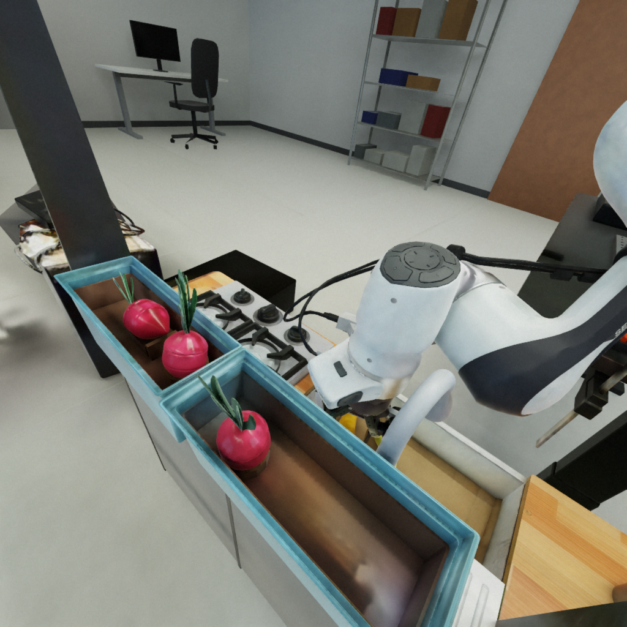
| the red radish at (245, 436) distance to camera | 25.8 cm |
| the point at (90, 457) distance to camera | 91.0 cm |
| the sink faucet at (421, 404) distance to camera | 24.8 cm |
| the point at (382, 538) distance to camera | 26.1 cm |
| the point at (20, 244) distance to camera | 89.6 cm |
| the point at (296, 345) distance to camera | 55.9 cm |
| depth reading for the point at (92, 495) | 83.7 cm |
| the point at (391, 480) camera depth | 25.0 cm |
